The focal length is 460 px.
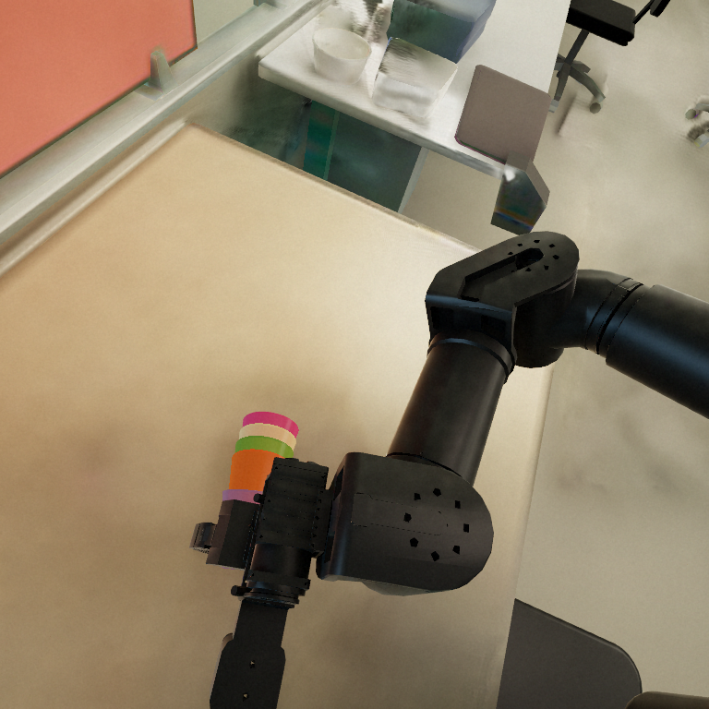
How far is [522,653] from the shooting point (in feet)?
3.239

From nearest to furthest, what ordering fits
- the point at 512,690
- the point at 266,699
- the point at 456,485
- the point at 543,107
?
the point at 456,485 → the point at 266,699 → the point at 512,690 → the point at 543,107

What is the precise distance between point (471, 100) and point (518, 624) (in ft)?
4.302

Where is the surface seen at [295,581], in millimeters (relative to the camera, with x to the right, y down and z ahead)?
(-39, 151, 306)

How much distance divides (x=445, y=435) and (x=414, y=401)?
4.6 cm

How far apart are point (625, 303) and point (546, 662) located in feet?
3.067

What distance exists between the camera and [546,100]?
4.413 ft

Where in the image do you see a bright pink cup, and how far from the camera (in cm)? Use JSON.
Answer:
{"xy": [279, 421], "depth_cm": 60.6}

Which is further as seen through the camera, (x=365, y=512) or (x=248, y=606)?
(x=248, y=606)

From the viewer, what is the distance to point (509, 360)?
42.0 centimetres

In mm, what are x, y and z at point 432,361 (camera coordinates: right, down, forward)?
(71, 6, 418)

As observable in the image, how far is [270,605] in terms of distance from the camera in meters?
0.353

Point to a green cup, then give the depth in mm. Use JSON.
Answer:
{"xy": [282, 450], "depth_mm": 589}

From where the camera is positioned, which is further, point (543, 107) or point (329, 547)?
point (543, 107)

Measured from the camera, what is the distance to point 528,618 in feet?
3.365

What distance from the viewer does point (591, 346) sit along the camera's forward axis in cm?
43.2

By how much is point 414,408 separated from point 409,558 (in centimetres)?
13.6

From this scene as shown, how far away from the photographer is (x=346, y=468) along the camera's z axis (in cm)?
30.4

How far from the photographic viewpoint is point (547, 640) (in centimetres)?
101.1

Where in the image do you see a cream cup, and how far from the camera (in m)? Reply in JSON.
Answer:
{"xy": [246, 432], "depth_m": 0.599}
